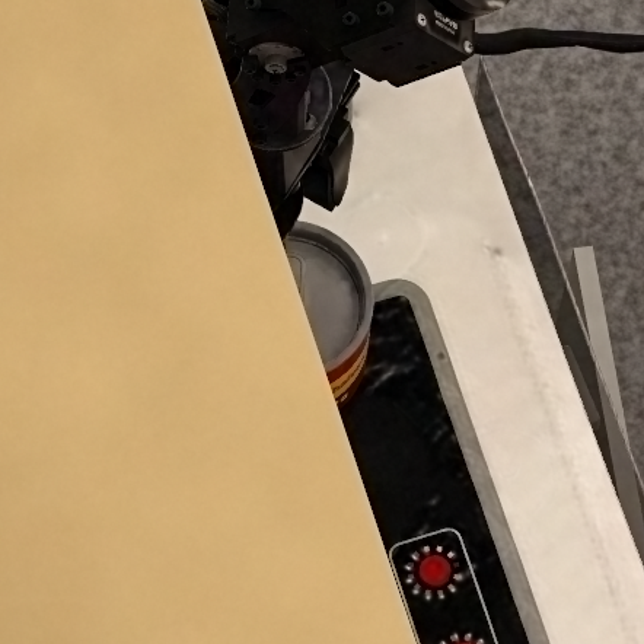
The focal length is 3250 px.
Report the depth value at pixel (x=566, y=134). Roughly is fine.
203 cm
Which of pixel (x=590, y=286) and pixel (x=630, y=22) is at the greater distance from the camera?
pixel (x=630, y=22)
I'd like to know which is nearer the camera: pixel (x=331, y=77) or pixel (x=230, y=504).
pixel (x=230, y=504)
Find the real distance, not the image one, between pixel (x=331, y=77) and pixel (x=47, y=241). Roughly is fine.
50 cm
What's the distance to pixel (x=47, y=241) from the camera position? Roughly is fine.
68 cm
Is pixel (x=246, y=316) nearer than 30 cm to the camera or not? Reply YES or NO.
NO
Measure how far pixel (x=230, y=504) and pixel (x=566, y=134) are from each other. Roughly is fine.
139 cm
